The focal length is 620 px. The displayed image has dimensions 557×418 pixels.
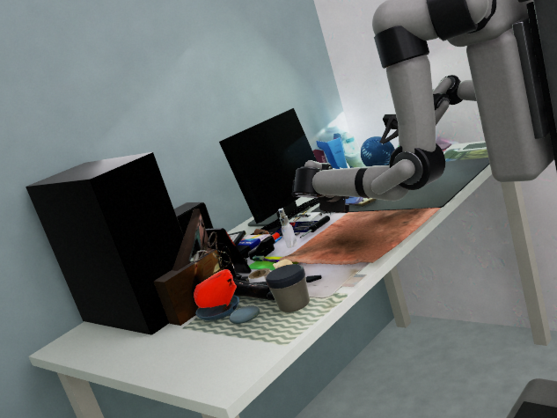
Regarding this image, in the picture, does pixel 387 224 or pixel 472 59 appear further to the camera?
pixel 387 224

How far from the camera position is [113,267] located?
1.362m

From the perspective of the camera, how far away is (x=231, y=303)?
140.0 centimetres

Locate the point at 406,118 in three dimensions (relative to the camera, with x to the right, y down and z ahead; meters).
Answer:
(0.233, -0.164, 1.122)

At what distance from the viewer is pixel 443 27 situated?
1051 mm

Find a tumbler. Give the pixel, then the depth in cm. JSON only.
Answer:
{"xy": [296, 302], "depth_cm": 126.5}

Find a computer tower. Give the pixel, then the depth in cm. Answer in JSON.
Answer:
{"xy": [121, 228], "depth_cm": 132.6}

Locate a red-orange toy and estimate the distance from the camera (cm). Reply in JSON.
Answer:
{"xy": [210, 287], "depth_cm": 135.5}

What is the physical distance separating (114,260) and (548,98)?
93.6 cm

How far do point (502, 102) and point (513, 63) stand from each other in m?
0.073

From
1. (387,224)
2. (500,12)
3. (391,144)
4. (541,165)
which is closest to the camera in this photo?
(500,12)

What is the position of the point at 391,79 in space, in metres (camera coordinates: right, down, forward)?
(0.204, -0.234, 1.120)

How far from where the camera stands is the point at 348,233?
1.599 m

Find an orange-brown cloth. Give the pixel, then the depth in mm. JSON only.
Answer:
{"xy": [377, 228], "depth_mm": 1572}

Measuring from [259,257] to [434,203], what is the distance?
483 mm

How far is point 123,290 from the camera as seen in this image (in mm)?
1377

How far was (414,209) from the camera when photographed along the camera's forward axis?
64.67 inches

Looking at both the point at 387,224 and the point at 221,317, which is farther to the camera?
the point at 387,224

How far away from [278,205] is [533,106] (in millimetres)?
803

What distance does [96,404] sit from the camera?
1.538 metres

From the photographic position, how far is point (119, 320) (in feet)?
4.761
